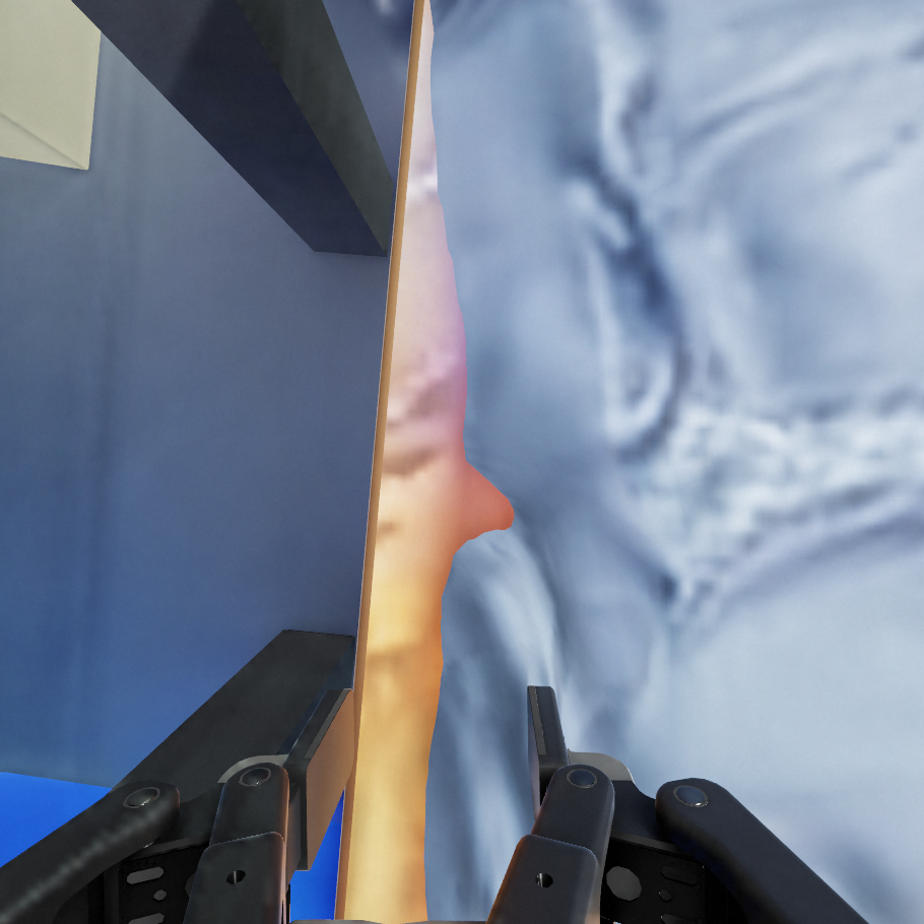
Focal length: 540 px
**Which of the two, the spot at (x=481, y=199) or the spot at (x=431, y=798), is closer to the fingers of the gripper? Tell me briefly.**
The spot at (x=431, y=798) is nearer.

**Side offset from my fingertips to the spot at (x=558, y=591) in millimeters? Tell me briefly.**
Roughly 33 mm to the right.

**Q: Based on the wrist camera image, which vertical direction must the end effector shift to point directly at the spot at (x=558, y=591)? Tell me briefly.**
The gripper should go up.

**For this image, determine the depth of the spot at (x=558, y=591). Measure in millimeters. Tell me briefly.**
I'd say 155 mm.

